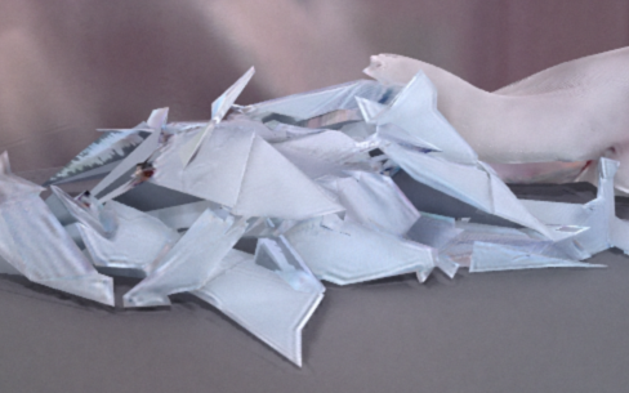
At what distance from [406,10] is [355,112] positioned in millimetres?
306

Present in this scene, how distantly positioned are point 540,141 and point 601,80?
0.165ft

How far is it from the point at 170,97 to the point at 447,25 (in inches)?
7.59

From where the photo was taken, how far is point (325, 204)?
1.421ft

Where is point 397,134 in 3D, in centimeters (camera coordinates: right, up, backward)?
(3.2, 2.4, -46.0)

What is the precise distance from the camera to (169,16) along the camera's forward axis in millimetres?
712

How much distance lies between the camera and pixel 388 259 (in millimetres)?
446

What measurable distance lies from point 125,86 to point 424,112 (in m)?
0.302

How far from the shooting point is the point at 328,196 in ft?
1.432

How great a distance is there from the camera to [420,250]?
0.450 meters

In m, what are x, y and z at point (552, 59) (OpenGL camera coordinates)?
(0.169, 0.097, -0.861)

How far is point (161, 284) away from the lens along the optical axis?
0.430 meters

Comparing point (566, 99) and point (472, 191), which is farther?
point (566, 99)

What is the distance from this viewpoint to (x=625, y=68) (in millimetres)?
544

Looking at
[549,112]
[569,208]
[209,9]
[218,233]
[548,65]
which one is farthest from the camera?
[548,65]

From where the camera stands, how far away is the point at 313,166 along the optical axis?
1.478 feet

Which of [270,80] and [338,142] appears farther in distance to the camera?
[270,80]

